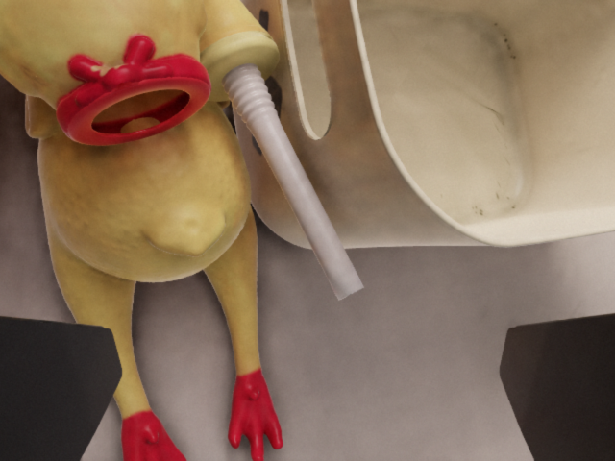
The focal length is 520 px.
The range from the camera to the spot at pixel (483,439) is 34.5 cm.
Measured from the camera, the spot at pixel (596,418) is 6.5 cm away.
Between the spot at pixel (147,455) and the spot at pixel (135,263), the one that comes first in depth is the spot at pixel (135,263).
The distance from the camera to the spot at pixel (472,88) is 37.4 cm.
